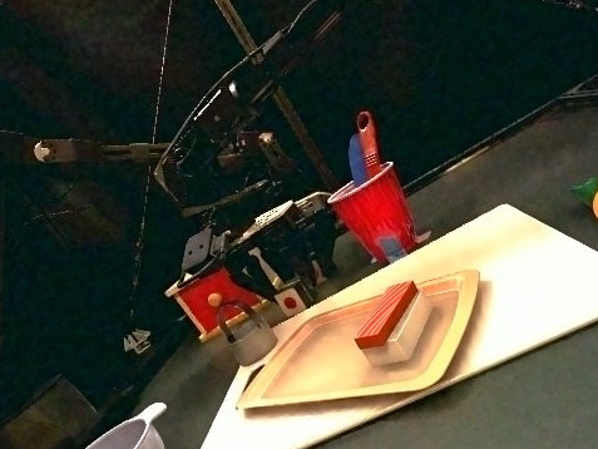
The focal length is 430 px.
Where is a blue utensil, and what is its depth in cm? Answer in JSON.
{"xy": [357, 164], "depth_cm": 60.5}
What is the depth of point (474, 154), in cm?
82.0
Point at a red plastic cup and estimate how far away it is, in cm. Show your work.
Pixel: (377, 226)
Edge pixels: (353, 233), (406, 203)
Apparent span = √((406 − 353)² + (233 − 203)²) = 61 px
Actual span ≈ 7.8 cm
Depth = focal length × actual span ÷ apparent span = 430 × 7.8 ÷ 61 = 55.0 cm
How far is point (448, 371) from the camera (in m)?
0.290
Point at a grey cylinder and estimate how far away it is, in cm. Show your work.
Pixel: (250, 344)
Edge pixels: (225, 303), (263, 357)
Apparent span = √((263 − 225)² + (357 − 303)²) = 66 px
Actual span ≈ 7.7 cm
Depth = focal length × actual span ÷ apparent span = 430 × 7.7 ÷ 66 = 50.2 cm
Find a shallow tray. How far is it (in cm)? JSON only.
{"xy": [315, 348], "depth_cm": 43.9}
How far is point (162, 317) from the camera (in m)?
1.029
